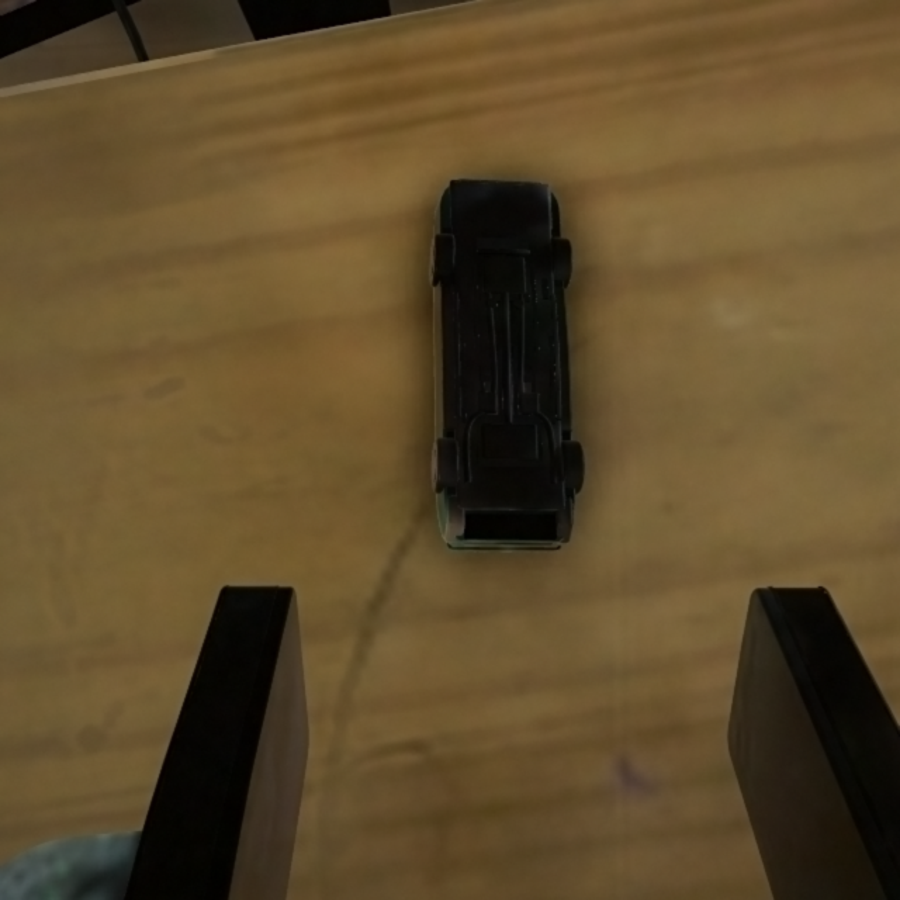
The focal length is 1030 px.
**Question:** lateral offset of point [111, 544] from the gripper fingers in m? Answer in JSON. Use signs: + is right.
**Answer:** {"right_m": -0.074}

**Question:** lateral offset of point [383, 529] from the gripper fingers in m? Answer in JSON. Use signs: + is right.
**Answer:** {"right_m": -0.020}

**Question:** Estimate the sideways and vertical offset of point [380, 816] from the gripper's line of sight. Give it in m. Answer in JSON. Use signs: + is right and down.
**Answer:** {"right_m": -0.020, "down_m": 0.090}

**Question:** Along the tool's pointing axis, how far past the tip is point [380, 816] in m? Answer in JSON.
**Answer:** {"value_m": 0.056}

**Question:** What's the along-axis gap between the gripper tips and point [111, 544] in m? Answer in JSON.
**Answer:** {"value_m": 0.087}

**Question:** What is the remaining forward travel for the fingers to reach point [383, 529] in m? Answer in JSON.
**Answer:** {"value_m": 0.088}

